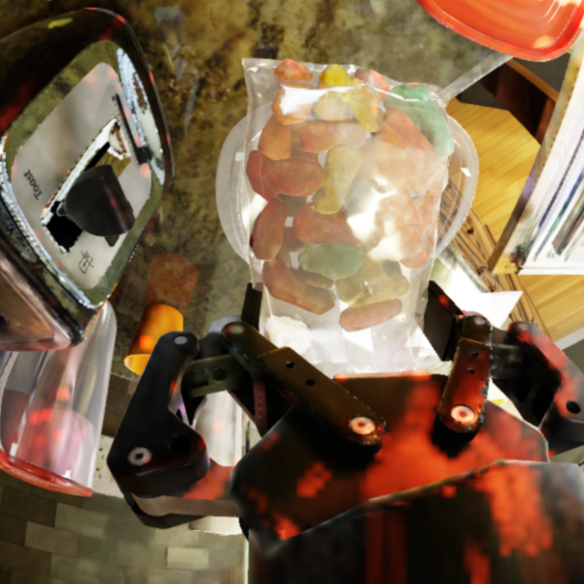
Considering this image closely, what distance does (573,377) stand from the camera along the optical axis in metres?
0.09

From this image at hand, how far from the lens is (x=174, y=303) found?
0.46 m

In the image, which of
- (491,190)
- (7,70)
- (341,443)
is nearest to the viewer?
(341,443)

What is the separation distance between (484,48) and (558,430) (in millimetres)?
263

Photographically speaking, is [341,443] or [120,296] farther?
[120,296]

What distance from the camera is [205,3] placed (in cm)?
17.8

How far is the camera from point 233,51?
0.21 m

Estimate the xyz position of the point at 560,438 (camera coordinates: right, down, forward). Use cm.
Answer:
(7.9, 4.3, 7.7)

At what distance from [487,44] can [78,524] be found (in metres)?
0.84

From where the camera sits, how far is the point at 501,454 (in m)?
0.07

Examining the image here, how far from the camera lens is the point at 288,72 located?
0.354ft

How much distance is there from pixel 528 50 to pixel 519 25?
0.02 metres

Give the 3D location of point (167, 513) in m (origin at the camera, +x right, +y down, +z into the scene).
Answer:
(-0.030, 0.054, 0.072)

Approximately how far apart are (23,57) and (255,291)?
0.17 m

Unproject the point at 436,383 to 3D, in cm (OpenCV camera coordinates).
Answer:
(4.2, 2.6, 9.5)

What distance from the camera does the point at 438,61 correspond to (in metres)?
0.21

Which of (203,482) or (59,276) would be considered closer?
(203,482)

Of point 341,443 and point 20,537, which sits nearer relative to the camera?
point 341,443

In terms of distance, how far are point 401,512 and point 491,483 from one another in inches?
0.51

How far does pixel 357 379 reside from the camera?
9.8 centimetres

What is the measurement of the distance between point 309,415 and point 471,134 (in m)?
1.45

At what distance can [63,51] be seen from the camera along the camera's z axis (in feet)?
0.42

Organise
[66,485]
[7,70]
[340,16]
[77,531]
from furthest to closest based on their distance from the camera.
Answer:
[77,531]
[66,485]
[340,16]
[7,70]
